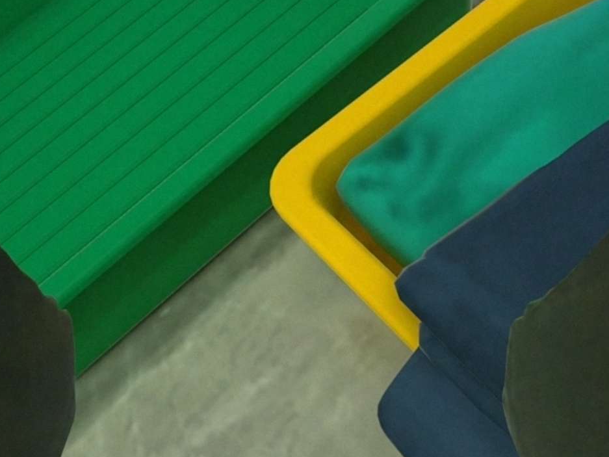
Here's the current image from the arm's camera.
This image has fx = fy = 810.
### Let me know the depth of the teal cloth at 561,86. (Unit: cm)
26.5 centimetres.

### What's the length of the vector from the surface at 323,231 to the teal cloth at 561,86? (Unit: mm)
91 millimetres.

